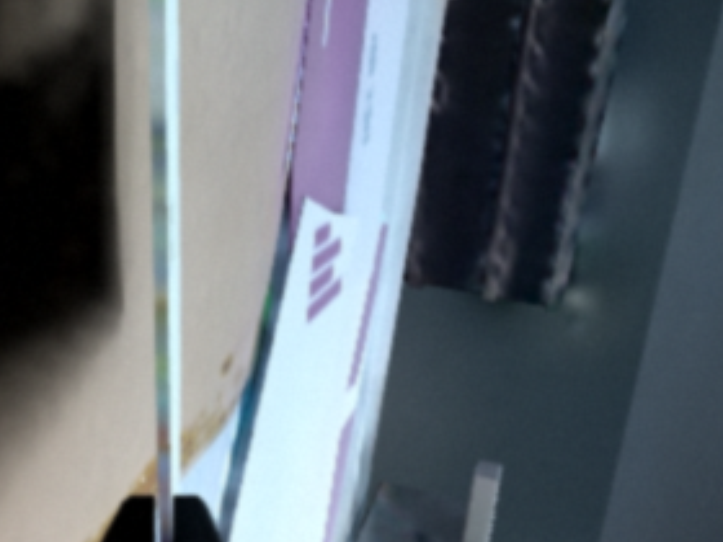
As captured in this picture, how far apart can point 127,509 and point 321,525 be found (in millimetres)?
796

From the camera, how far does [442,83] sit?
1.633 meters

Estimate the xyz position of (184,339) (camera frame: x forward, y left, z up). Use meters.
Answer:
(0.404, 0.063, -0.024)

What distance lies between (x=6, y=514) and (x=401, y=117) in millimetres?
747

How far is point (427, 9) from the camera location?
3.357 ft

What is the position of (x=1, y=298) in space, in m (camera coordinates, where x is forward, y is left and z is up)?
(0.242, 0.078, -0.006)

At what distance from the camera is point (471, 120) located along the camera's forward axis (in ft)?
5.481

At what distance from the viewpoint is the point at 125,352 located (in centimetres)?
33.8

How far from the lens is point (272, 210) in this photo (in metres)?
0.514

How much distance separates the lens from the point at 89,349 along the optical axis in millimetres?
306

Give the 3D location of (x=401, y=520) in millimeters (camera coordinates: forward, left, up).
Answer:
(1289, -43, -276)

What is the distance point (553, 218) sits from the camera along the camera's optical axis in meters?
1.780

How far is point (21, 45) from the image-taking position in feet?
0.751

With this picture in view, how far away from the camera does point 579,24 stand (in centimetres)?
151.4
